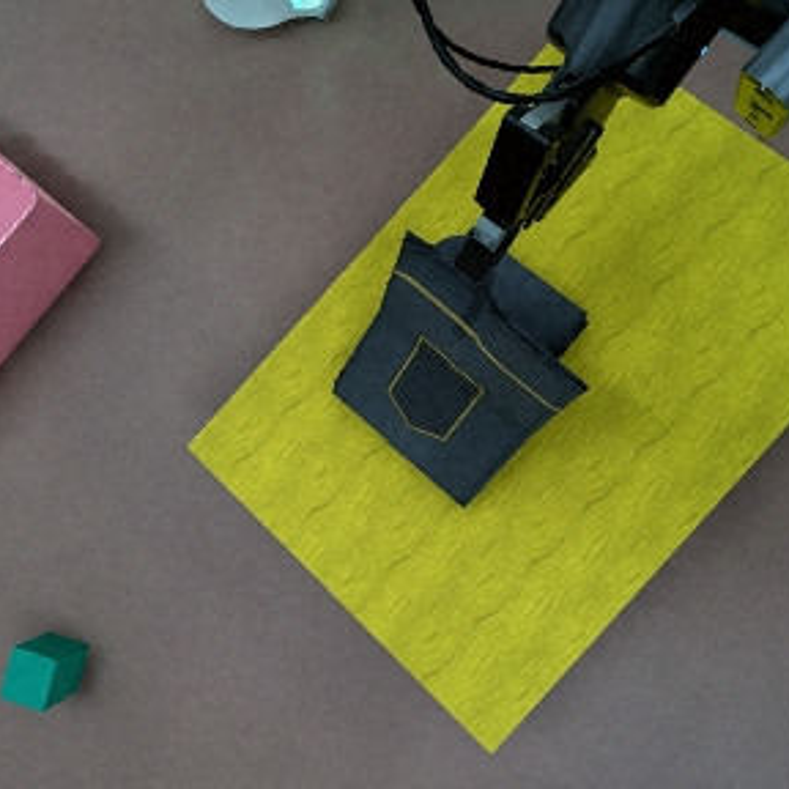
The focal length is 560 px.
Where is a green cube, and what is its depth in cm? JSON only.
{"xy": [47, 672], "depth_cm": 53.8}
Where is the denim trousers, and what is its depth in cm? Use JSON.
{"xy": [502, 365], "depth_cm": 37.8}
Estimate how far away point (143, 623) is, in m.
0.583
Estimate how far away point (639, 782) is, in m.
0.505
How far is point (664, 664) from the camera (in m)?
0.513
